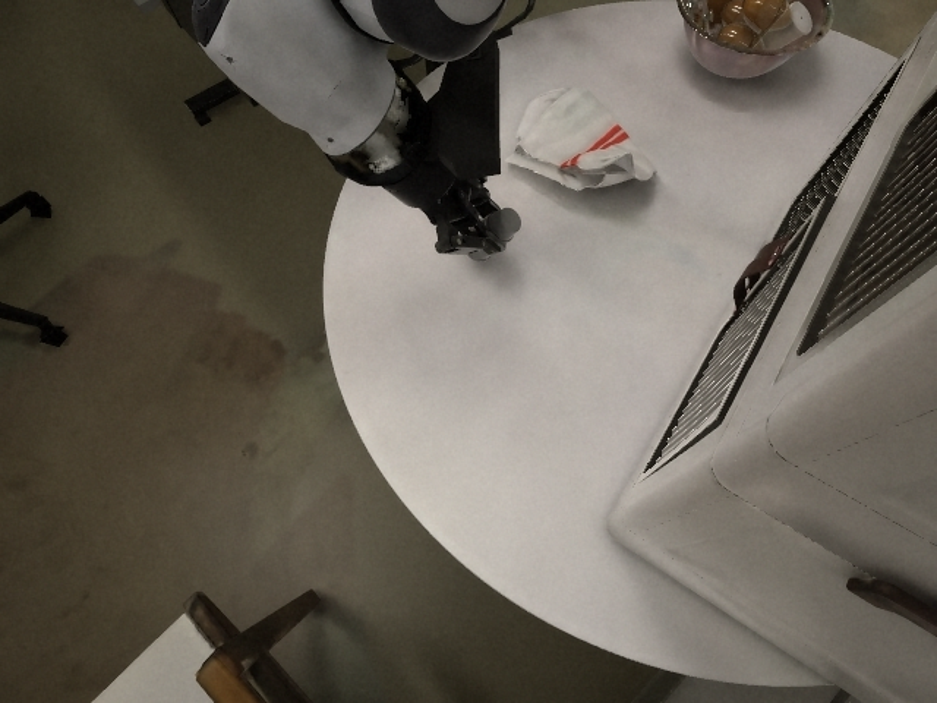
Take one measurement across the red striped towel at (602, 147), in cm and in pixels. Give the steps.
Actual size ≈ 19.1 cm
Opposite edges: (522, 116), (655, 168)
Apparent size = sqrt((655 - 522)^2 + (168 - 116)^2) = 143 px
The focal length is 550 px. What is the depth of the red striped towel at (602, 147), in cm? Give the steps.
Distance = focal length * actual size / apparent size = 550 * 19.1 / 143 = 73.5 cm
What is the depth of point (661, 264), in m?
0.655
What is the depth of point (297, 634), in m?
1.169
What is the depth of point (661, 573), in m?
0.517
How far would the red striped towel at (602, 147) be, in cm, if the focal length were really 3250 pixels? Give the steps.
Distance = focal length * actual size / apparent size = 3250 * 19.1 / 143 = 434.1 cm
